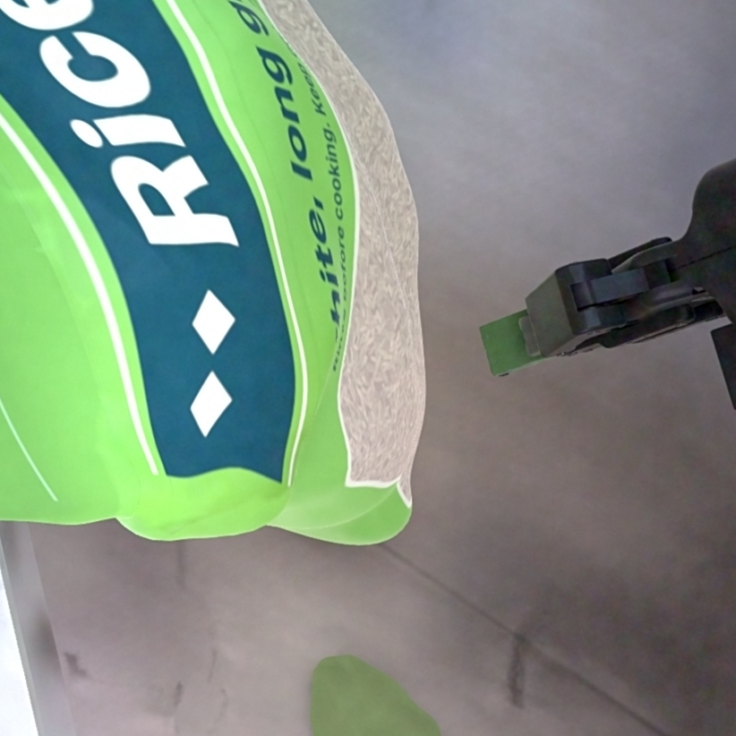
Question: Determine whether pixel (161,25) or pixel (57,376) is closer to the camera.
Answer: pixel (57,376)

Question: How far back is pixel (632,286) relative to pixel (67,437), as seen by the camera in centimeters? Round it.
Answer: 13 centimetres

Question: Depth reading at pixel (261,279) in centimeters? Round it.
Answer: 45 centimetres

Question: Does pixel (59,139) lie beyond 20 centimetres of the camera? Write 1 for yes and 0 for no.
Answer: 1

